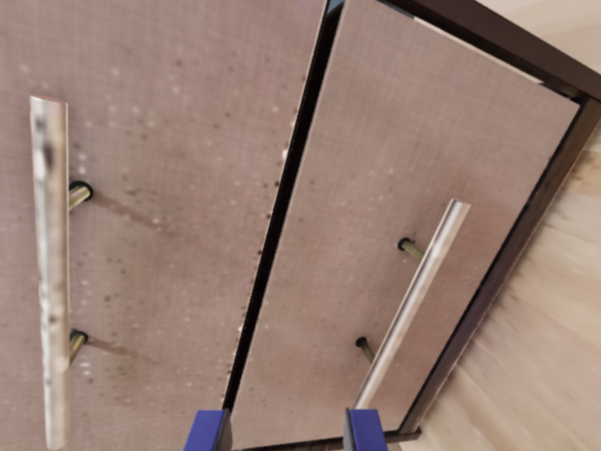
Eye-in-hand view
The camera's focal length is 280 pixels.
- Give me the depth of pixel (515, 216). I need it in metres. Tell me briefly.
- I'd say 0.241 m.
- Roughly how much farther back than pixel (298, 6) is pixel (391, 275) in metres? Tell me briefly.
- Depth difference is 0.089 m.
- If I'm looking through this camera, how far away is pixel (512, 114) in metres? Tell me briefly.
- The camera is 0.200 m from pixel (512, 114).
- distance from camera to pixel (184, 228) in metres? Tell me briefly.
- The depth is 0.169 m.
